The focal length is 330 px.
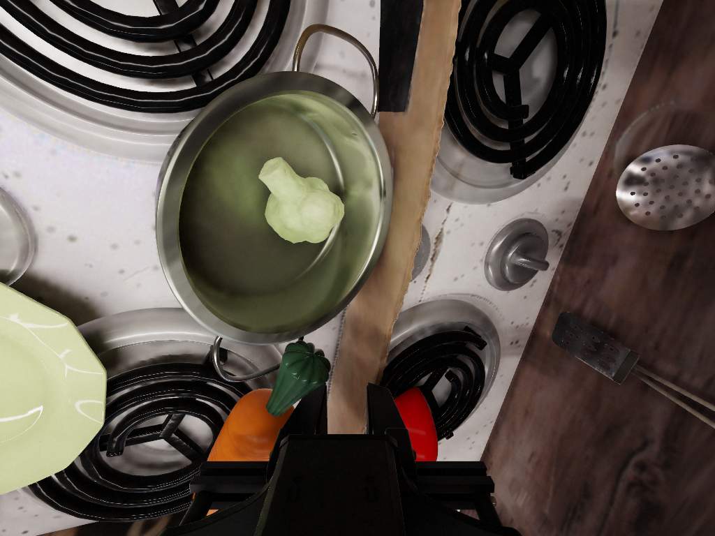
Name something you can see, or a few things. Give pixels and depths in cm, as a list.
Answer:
- skimmer ladle (669,188): 17.5 cm
- metal pot (250,280): 14.0 cm
- light green broccoli (290,205): 11.7 cm
- dark grey slotted spatula (623,367): 18.8 cm

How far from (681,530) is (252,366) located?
0.25 m

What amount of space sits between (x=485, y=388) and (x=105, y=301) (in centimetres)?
24.8

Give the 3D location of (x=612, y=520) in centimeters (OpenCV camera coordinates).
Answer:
(16.2, 16.0, 20.8)

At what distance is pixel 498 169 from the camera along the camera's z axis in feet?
0.60

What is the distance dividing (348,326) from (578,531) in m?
0.22

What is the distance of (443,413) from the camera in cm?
23.3

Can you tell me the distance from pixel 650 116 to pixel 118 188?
0.28m

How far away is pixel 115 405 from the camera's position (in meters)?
0.14

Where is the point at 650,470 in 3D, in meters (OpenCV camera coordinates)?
(0.170, 0.118, 0.191)

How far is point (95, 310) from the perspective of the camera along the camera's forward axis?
5.51 inches

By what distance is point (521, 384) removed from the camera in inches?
10.67

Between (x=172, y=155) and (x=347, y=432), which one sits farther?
(x=347, y=432)

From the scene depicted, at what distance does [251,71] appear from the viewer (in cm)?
11.2

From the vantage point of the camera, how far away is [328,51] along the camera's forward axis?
0.443ft

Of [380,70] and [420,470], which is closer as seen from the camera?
[420,470]

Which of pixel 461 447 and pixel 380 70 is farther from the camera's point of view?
pixel 461 447

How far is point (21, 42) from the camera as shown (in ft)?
0.30
